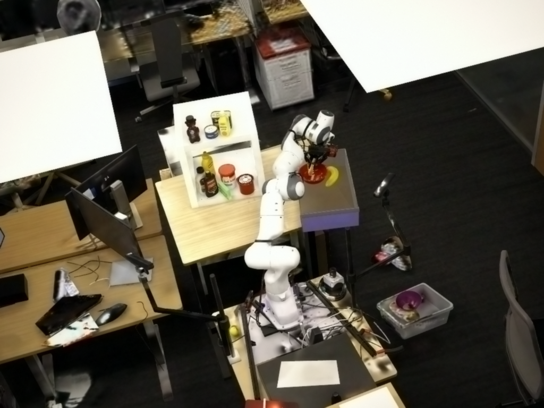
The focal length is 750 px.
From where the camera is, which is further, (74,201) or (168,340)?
(168,340)

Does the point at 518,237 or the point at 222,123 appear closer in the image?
the point at 222,123

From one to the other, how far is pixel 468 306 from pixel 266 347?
1619mm

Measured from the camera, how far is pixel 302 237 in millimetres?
4821

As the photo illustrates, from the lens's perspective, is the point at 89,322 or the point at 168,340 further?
the point at 168,340

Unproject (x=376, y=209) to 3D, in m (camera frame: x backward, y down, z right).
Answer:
(-5.323, 0.040, 0.743)

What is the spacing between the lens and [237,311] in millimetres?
3729

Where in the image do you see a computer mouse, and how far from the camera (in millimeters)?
(120, 307), 3851 millimeters

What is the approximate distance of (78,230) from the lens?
413.5 cm

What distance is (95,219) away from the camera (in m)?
3.943

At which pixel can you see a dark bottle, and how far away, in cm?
(210,182), 391.2 cm

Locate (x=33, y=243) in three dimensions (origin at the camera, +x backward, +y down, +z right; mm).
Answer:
(-4341, 227, -1383)

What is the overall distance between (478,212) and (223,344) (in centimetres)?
247.3

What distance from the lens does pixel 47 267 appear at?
13.844ft

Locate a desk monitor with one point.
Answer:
[103, 220]

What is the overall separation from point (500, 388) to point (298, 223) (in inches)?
58.70

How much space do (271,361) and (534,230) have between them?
2476 millimetres

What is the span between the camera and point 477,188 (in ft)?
17.593

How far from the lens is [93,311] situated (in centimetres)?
392.8

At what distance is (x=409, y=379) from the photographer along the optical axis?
423.8cm
